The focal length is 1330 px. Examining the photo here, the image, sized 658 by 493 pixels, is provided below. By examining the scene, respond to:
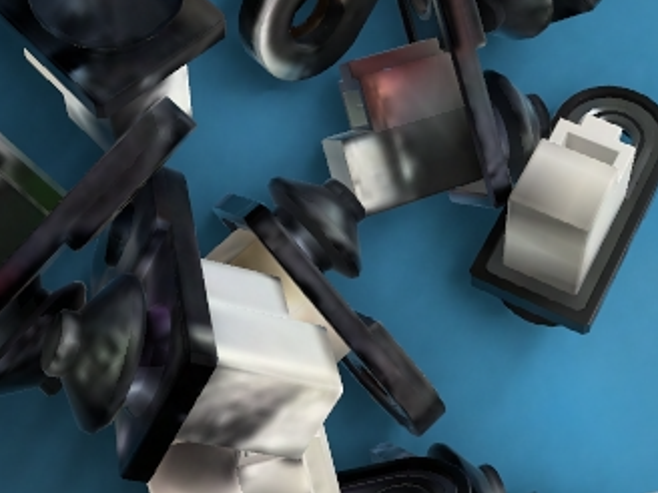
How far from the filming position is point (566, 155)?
7.59 inches

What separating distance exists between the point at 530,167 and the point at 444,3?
0.03 m

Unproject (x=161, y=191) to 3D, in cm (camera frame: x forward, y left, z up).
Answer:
(17.3, 2.2, 0.7)

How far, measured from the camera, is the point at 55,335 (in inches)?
6.17

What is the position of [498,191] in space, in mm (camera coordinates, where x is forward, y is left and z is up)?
(195, -25, 8)

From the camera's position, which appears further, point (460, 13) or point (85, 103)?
point (460, 13)

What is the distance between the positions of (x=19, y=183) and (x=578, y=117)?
9.7 cm

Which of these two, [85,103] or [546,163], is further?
[546,163]

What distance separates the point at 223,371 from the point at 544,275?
0.07 m

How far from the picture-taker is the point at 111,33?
0.16 metres

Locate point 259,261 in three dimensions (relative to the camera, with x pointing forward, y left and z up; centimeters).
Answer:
(18.3, 0.9, -0.2)

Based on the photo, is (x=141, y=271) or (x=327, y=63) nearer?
(x=141, y=271)

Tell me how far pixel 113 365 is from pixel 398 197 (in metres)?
0.06

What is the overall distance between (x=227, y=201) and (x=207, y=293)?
2.8cm

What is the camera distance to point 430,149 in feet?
0.64

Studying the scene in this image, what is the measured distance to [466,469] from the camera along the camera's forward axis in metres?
0.20

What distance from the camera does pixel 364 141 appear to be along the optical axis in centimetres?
19.3

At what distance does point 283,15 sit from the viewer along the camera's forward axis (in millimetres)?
185

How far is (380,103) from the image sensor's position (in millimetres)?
193

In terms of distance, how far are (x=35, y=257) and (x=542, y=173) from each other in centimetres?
7.4

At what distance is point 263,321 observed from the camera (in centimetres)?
16.8
